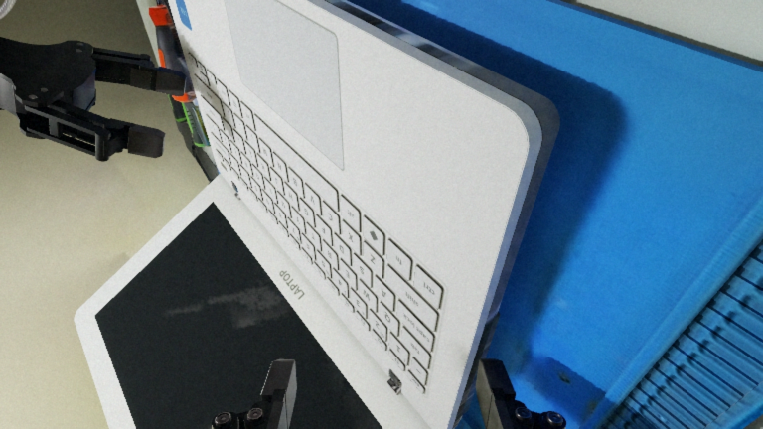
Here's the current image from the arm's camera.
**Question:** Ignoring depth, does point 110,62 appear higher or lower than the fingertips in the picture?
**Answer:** higher

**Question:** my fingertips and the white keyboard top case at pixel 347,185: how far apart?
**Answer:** 3.3 inches

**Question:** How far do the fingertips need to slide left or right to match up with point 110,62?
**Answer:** 7.6 inches left

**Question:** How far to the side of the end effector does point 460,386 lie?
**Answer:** 1.3 inches right

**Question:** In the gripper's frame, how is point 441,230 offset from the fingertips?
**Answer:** 0.8 inches right / 2.3 inches up / 0.2 inches forward

